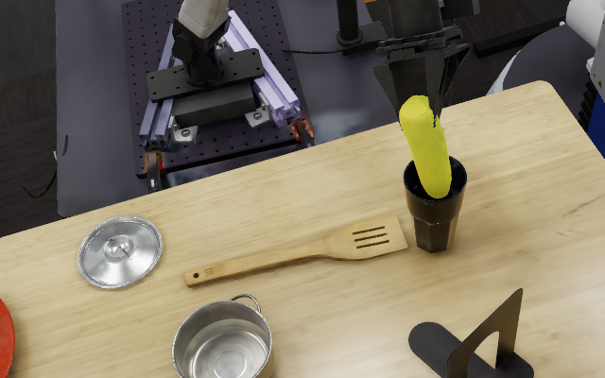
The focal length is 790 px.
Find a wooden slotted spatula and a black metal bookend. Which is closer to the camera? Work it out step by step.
Wooden slotted spatula: pixel (325, 248), depth ≈ 105.3 cm
Black metal bookend: pixel (443, 349), depth ≈ 95.2 cm
Comparison: 95.2 < 105.3
Closer: black metal bookend
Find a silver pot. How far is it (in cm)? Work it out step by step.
Position in the image: (220, 326)
Edge pixels: (175, 335), (271, 335)
Size in pixels = 271 − 175 = 96 px
True size ≈ 11.7 cm
Distance from the camera = focal length × true size ÷ size in pixels = 790 × 11.7 ÷ 96 = 96.3 cm
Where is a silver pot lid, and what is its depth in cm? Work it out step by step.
Position in the image: (117, 254)
Edge pixels: (79, 272), (159, 232)
Size in pixels = √((159 − 79)² + (272 − 232)²) = 89 px
True size ≈ 12.1 cm
Distance from the camera = focal length × true size ÷ size in pixels = 790 × 12.1 ÷ 89 = 107.4 cm
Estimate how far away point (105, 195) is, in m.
1.295
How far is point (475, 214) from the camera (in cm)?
107.1
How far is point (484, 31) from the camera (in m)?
2.486
